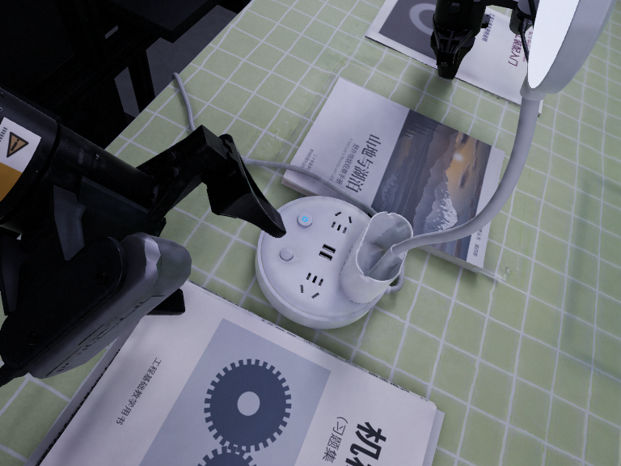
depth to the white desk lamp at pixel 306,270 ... 0.38 metres
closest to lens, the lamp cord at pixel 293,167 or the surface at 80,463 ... the surface at 80,463
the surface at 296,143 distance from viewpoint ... 0.48 metres
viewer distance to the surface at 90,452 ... 0.29 metres
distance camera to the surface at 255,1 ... 0.60 metres
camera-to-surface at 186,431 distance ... 0.30 metres
